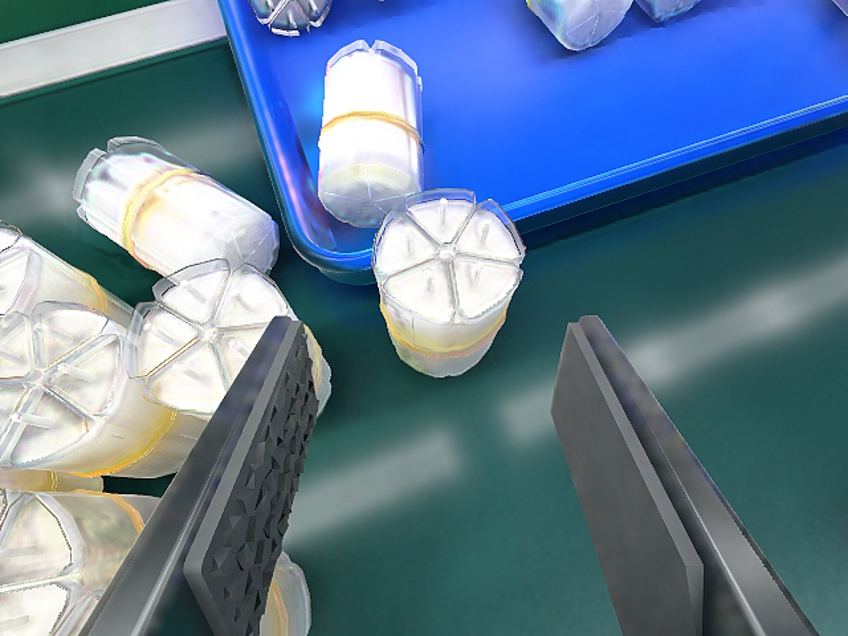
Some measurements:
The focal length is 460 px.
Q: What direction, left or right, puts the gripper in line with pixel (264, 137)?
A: Left.
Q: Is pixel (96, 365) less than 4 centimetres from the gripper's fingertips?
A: No.
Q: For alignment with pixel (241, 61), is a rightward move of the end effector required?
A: No.
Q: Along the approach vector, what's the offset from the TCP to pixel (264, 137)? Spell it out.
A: Ten centimetres.
